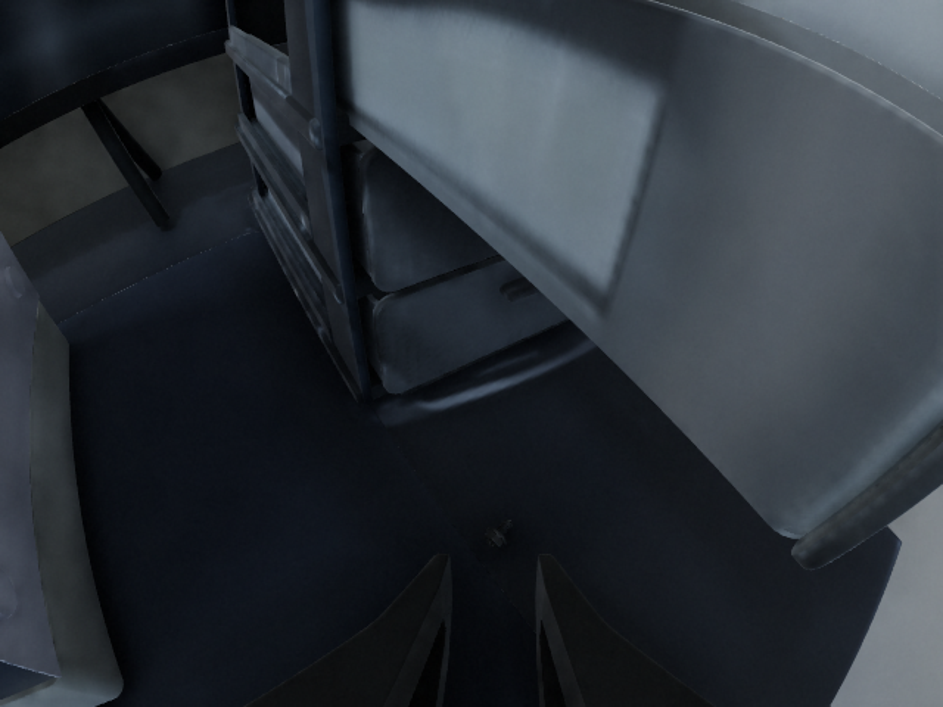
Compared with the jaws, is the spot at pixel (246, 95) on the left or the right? Left for the spot at pixel (246, 95).
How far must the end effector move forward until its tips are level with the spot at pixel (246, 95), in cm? 16.1 cm.
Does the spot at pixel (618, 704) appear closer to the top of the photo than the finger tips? No.
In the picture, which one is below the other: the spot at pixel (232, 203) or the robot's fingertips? In the picture, the robot's fingertips are below the spot at pixel (232, 203).
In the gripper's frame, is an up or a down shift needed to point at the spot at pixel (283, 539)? Go down.
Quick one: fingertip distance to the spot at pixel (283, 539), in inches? About 2.8 in.
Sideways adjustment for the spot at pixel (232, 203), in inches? It comes to 6.5 in left.
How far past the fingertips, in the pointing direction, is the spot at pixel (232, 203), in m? That'd be 0.192 m.
